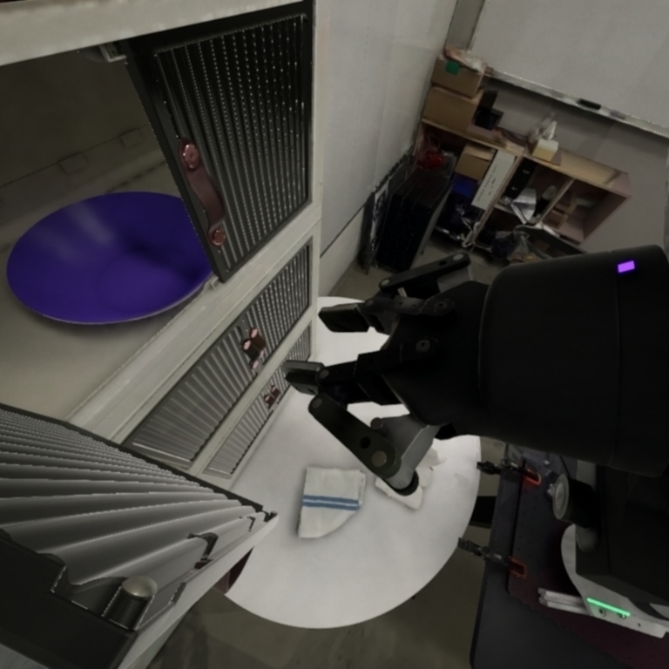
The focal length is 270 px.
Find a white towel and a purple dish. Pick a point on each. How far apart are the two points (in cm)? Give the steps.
White towel: pixel (316, 517), depth ≈ 66.5 cm
Purple dish: pixel (107, 245), depth ≈ 35.0 cm
Offset across the image ≈ 60.1 cm
Depth offset = 66.5 - 35.0 = 31.5 cm
Total distance = √(offset across the image² + depth offset²) = √(60.1² + 31.5²) = 67.9 cm
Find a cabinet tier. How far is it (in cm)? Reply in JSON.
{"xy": [236, 344], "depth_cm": 41.4}
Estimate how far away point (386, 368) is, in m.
0.13
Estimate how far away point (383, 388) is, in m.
0.15
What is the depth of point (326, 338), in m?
0.96
